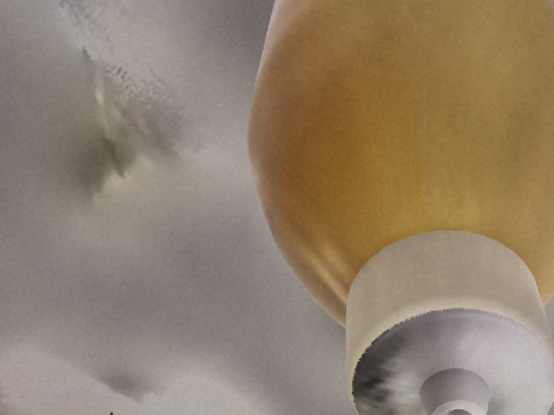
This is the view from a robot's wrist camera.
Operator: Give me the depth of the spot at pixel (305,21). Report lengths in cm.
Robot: 20.5 cm
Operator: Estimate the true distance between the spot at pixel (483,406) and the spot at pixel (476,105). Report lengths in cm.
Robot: 6.2 cm
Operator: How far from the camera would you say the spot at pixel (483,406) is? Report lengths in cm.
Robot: 13.9 cm
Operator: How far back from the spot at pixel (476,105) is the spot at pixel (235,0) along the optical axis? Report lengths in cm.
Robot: 22.0 cm
